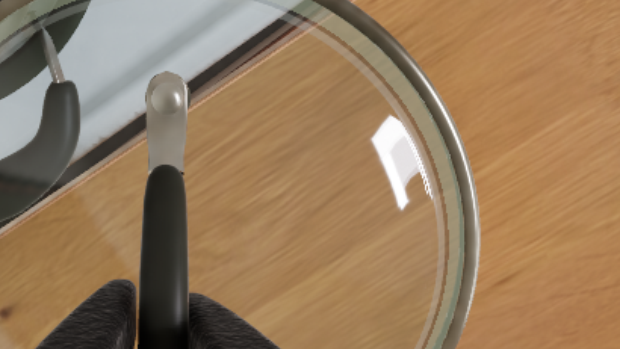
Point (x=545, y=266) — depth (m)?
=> roughly 0.38 m
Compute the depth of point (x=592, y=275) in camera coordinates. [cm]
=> roughly 39 cm
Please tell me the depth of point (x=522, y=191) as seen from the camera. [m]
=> roughly 0.37 m
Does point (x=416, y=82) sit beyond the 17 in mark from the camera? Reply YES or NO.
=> NO
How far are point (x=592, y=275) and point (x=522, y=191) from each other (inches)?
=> roughly 2 in
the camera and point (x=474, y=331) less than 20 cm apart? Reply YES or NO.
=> NO
